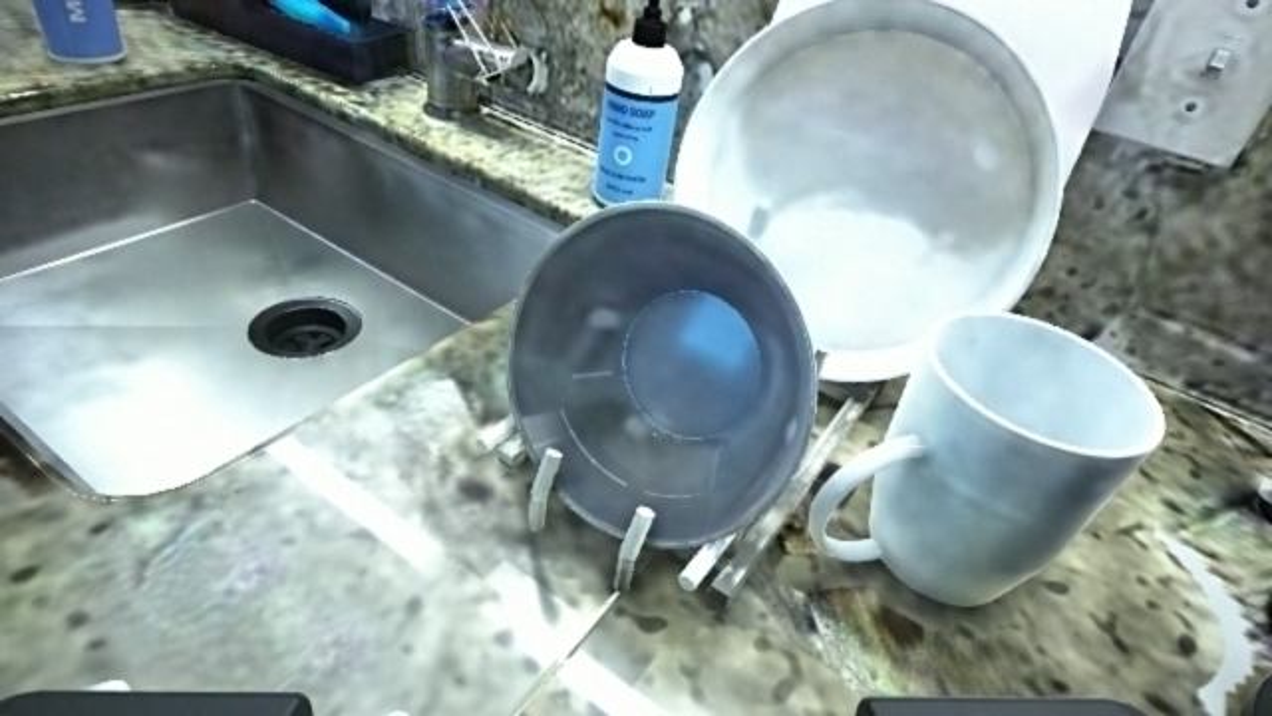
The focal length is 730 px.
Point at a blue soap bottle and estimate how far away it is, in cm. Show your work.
Pixel: (640, 174)
Edges: (602, 100), (677, 108)
Size in the image = √((677 - 602)² + (108 - 100)²) = 75 px
Physical size ≈ 5.9 cm
Distance = focal length · physical size / size in the image = 730 · 5.9 / 75 = 57.4 cm
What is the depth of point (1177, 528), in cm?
40.5
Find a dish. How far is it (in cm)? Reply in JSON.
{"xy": [664, 404], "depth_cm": 35.4}
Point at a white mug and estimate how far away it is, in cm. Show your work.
Pixel: (1054, 402)
Edges: (908, 585), (1078, 336)
Size in the image = √((1078 - 908)² + (585 - 336)²) = 301 px
Physical size ≈ 13.6 cm
Distance = focal length · physical size / size in the image = 730 · 13.6 / 301 = 33.0 cm
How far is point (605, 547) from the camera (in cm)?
34.1
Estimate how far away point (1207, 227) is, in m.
0.47
